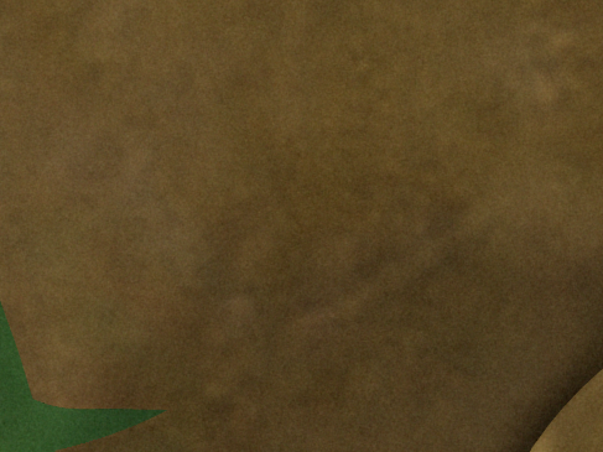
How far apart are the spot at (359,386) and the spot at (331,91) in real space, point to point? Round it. 5 centimetres
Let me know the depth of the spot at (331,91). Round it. 20 centimetres
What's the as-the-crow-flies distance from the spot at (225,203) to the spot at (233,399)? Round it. 3 centimetres
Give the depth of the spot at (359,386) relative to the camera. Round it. 20 centimetres
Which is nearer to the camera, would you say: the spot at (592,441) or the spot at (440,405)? the spot at (592,441)
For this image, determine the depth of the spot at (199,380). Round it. 20 centimetres
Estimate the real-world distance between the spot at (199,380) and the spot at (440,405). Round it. 4 centimetres
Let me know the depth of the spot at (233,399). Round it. 20 centimetres
